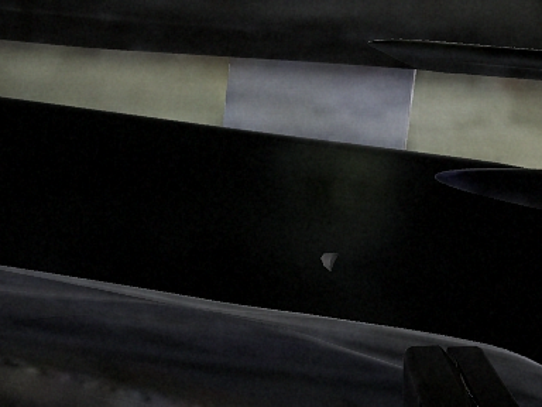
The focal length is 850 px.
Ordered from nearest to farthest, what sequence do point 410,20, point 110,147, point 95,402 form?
1. point 95,402
2. point 410,20
3. point 110,147

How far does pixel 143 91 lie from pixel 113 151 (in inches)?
3.51

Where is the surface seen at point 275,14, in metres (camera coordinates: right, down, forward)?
(0.003, -0.123, 0.559)

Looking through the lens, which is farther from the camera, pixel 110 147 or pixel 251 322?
pixel 110 147

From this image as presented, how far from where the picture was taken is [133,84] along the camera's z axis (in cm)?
68.9

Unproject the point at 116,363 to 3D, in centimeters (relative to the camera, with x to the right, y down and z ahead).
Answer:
(-5.4, 5.6, 29.8)

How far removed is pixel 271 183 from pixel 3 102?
215 millimetres

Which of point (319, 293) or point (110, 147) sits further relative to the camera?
point (110, 147)

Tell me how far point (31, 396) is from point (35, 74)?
474mm

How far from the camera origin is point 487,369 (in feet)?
0.492

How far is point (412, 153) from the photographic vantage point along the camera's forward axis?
583 mm

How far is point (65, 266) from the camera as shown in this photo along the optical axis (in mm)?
616

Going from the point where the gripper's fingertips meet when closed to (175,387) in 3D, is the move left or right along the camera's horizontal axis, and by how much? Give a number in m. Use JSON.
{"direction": "left", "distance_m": 0.065}

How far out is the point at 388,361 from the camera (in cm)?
31.8

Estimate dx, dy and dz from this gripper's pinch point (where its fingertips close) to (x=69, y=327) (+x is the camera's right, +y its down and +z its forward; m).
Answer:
(-0.109, 0.009, 0.157)

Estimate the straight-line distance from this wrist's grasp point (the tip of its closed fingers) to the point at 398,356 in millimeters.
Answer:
161

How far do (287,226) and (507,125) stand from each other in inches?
7.19

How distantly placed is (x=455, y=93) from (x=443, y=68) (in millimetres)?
211

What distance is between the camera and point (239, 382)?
292 millimetres

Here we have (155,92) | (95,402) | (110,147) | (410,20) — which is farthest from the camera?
(155,92)

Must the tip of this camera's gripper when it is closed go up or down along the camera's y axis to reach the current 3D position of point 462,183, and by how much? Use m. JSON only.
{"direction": "up", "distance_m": 0.048}

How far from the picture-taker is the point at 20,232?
2.045 feet

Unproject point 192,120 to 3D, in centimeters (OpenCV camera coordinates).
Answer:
(-6.2, -6.6, 67.9)

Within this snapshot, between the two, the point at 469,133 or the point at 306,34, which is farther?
the point at 469,133

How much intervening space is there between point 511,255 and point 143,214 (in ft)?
0.839

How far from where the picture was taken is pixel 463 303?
21.51 inches

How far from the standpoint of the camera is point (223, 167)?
598mm
